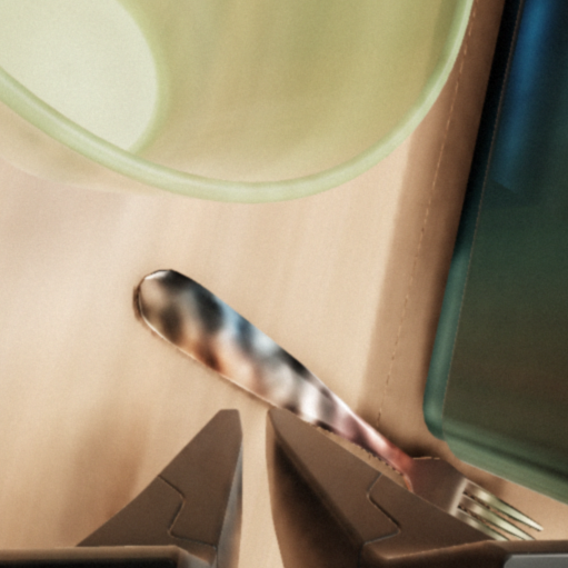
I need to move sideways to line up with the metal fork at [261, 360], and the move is 0.6 cm right.
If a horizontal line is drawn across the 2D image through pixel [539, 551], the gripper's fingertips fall above it.
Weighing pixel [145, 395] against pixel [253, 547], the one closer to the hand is pixel [145, 395].
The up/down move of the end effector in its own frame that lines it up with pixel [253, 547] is 6.2 cm down.
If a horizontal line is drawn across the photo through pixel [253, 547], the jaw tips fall above it.
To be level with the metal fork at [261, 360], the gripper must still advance 4.7 cm.
